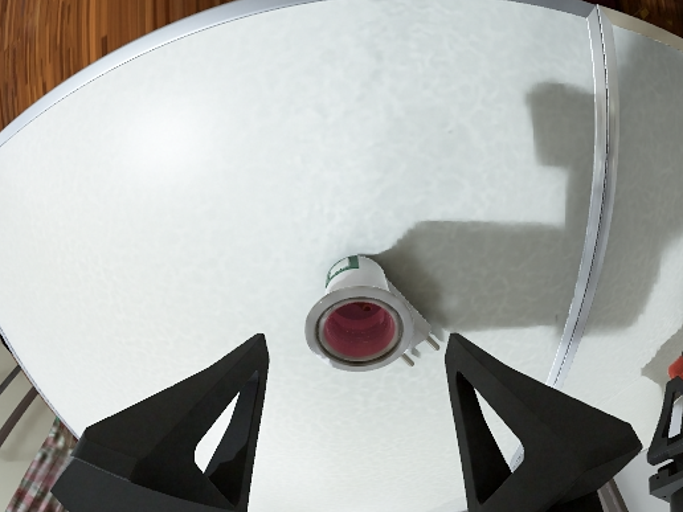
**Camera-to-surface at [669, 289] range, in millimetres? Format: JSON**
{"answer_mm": 166}

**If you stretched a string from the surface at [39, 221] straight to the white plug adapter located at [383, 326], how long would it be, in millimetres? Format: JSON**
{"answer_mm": 255}

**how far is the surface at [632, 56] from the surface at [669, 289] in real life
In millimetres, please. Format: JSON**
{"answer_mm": 198}

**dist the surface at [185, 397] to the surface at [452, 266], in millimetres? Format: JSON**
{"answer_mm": 147}

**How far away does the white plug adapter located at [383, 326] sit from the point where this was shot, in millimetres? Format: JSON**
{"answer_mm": 147}

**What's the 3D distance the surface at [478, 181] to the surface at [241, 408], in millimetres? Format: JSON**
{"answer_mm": 147}

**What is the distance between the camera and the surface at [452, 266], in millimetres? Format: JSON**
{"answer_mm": 167}

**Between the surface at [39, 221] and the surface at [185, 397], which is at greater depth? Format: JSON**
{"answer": "surface at [39, 221]"}

